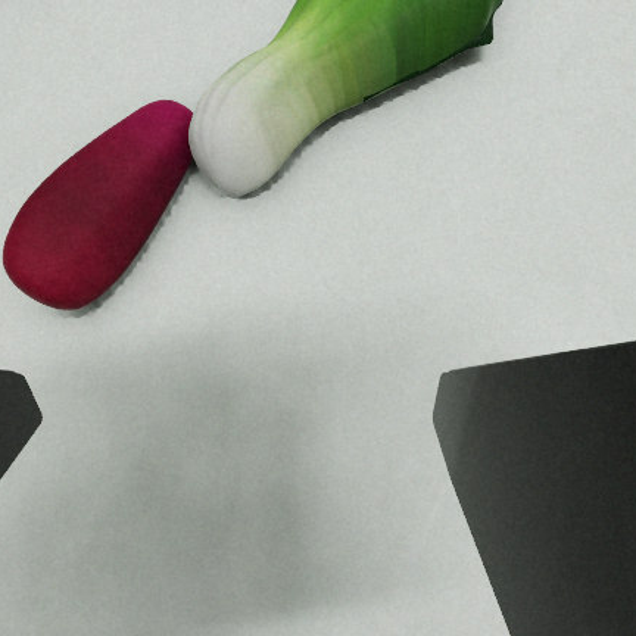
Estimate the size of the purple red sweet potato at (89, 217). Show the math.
True size: about 10.6 cm
Opposite edges: (27, 295), (180, 104)
Apparent size = sqrt((180 - 27)^2 + (295 - 104)^2) = 245 px
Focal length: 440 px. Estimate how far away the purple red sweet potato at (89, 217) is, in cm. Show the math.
Depth = focal length * true size / apparent size = 440 * 10.6 / 245 = 19.0 cm
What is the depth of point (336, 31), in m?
0.182
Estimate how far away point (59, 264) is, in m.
0.172
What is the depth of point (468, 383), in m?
0.063
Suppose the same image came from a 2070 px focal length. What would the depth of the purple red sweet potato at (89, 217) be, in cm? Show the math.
Depth = focal length * true size / apparent size = 2070 * 10.6 / 245 = 89.6 cm
